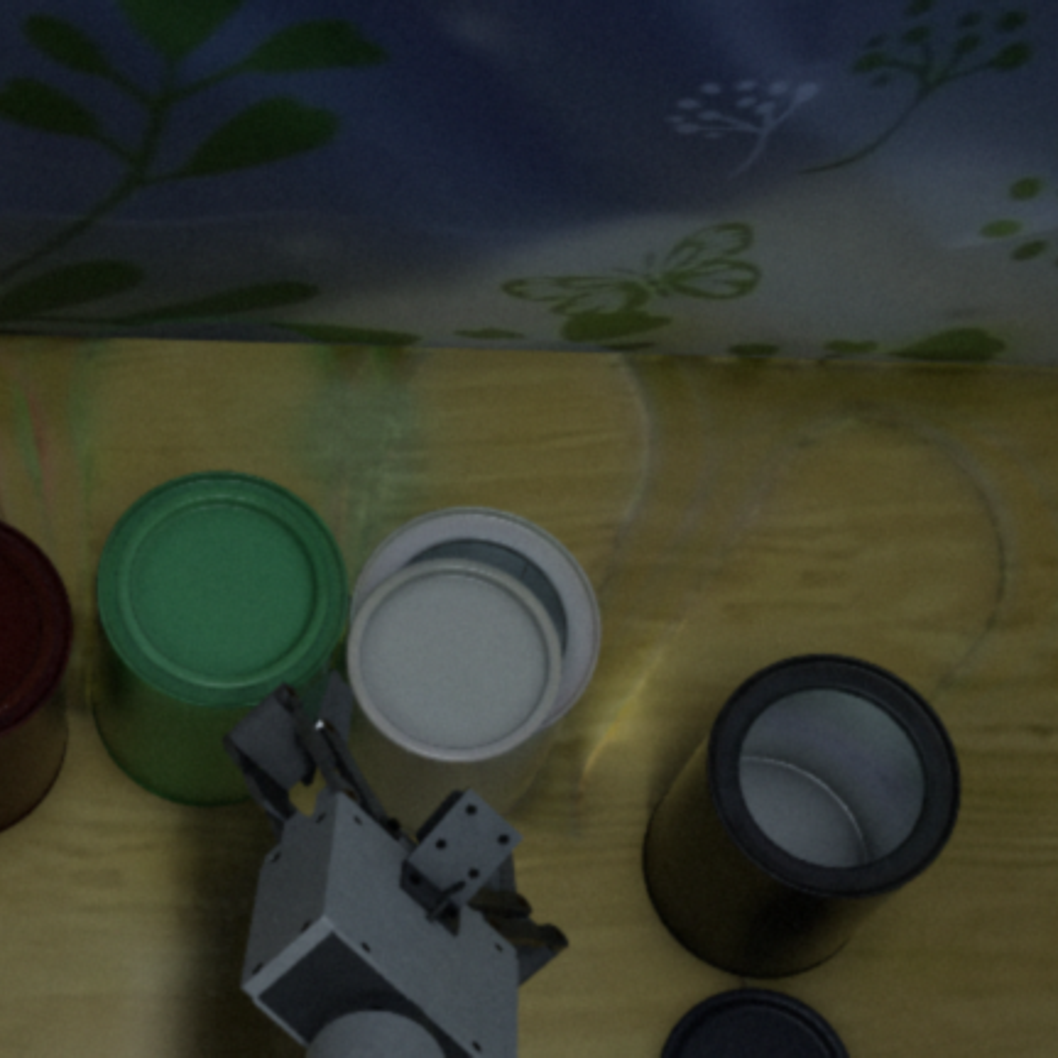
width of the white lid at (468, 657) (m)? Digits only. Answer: 0.09
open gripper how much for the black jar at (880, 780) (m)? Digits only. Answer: 0.10
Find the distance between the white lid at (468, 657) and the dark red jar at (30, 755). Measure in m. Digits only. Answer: 0.19
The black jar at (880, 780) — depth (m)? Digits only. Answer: 1.30
